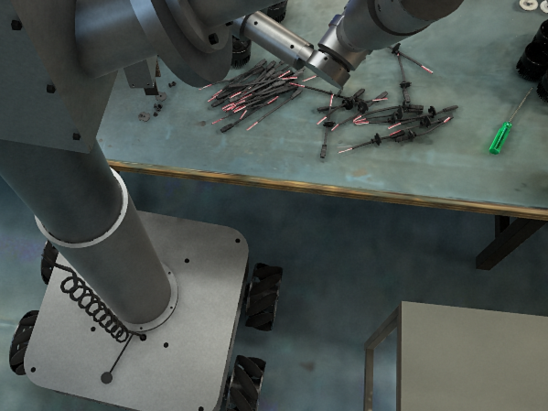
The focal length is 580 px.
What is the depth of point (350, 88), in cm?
118.4
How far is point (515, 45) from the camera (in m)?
1.189
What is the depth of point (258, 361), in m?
1.533
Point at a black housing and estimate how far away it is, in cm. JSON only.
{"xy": [536, 63], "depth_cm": 111.0}
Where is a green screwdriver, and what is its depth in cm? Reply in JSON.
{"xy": [499, 143], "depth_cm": 109.0}
